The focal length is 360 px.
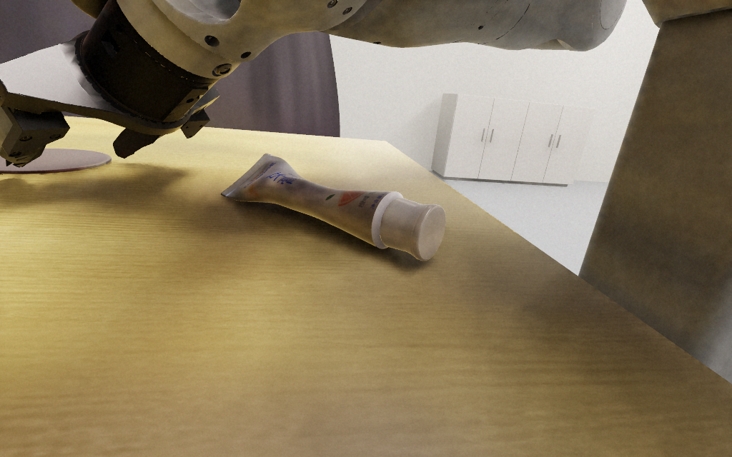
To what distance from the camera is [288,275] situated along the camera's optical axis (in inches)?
6.82

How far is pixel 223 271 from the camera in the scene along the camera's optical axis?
17.0 centimetres

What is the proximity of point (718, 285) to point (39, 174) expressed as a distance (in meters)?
0.46

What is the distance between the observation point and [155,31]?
0.620 feet

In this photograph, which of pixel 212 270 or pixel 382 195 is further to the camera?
pixel 382 195

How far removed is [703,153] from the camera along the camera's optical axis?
0.19 meters

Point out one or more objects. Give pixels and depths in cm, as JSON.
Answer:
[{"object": "toothpaste tube", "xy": [266, 188], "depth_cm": 24.0}]

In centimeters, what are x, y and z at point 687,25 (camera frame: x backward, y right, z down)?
(-20.3, 18.2, -11.5)

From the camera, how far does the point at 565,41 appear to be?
33.8 cm

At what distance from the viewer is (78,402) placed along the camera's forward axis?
0.320ft

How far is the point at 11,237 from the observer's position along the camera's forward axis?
0.599 feet

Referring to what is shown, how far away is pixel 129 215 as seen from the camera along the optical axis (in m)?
0.23

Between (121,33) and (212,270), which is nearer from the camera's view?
(212,270)

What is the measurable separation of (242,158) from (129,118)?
0.19 m

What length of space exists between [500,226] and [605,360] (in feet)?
0.49

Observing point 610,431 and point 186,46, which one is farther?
point 186,46

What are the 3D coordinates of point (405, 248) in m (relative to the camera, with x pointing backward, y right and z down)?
(-0.192, 0.021, 0.011)

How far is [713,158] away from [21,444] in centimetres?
29.7
